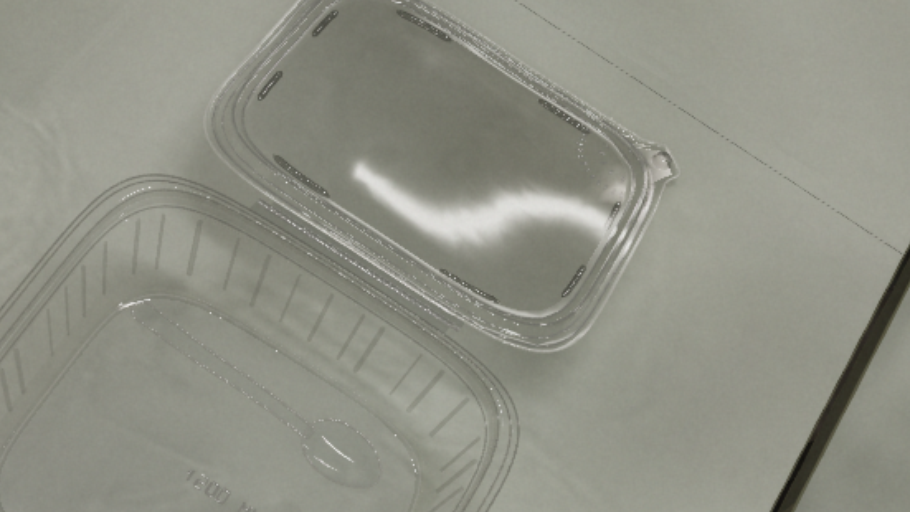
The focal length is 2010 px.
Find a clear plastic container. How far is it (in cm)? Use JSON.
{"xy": [514, 230], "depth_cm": 82.8}
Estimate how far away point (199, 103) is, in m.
0.84
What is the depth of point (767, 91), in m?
0.93
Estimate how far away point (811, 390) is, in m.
0.87
